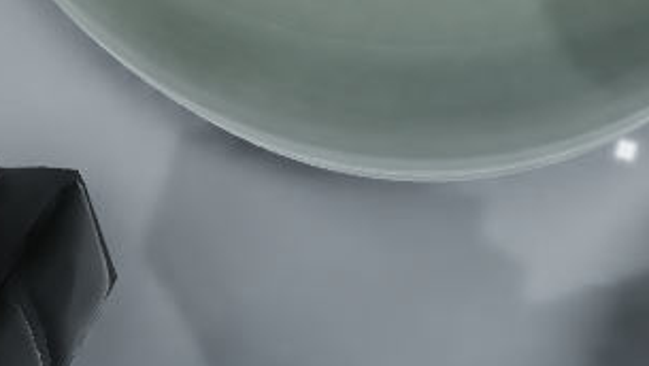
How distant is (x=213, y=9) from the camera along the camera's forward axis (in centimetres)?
8.1

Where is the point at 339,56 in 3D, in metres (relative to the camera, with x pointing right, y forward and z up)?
(0.002, 0.080, 0.013)

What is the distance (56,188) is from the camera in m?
0.11

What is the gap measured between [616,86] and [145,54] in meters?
0.05

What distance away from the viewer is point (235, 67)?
0.285ft

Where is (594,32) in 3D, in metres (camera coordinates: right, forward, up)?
(0.026, 0.076, 0.015)

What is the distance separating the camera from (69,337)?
10.5 centimetres

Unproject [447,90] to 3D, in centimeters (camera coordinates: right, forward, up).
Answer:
(1.3, 8.2, 1.0)

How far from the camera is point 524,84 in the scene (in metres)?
0.08

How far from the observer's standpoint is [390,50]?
7.8 centimetres

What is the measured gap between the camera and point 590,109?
0.09 meters

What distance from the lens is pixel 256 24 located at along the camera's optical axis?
8.0cm

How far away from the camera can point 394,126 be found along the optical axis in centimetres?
9.0
